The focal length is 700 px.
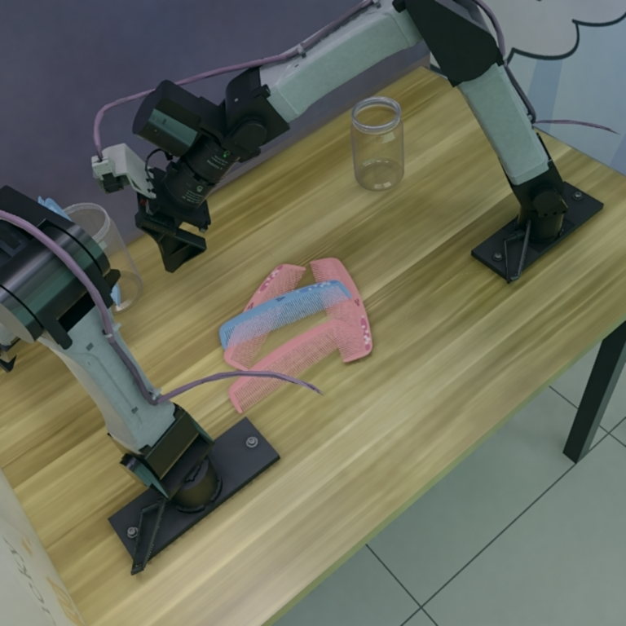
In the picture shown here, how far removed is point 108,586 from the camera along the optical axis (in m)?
0.811

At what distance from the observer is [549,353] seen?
0.930 metres

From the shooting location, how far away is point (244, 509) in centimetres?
84.8

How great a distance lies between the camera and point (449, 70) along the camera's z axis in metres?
0.768

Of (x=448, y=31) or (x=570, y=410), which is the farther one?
(x=570, y=410)

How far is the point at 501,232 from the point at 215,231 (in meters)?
0.452

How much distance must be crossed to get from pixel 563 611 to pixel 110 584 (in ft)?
3.279

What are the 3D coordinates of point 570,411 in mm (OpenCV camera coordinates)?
(617, 236, 1684)

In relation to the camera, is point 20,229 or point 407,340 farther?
point 407,340

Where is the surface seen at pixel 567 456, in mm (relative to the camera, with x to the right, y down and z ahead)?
(585, 330, 1611)

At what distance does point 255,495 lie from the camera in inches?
33.76

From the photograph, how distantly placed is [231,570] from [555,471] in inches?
40.31

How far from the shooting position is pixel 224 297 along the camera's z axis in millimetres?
1056

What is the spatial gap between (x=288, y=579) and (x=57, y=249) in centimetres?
45.6

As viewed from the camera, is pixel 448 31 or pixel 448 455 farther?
pixel 448 455

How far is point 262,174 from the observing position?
3.991ft

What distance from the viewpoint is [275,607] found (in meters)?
0.774

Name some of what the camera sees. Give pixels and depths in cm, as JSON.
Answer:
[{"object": "clear container", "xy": [376, 156], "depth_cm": 109.2}, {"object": "blue comb", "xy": [287, 297], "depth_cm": 102.8}, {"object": "pink comb", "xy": [354, 314], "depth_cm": 100.0}]
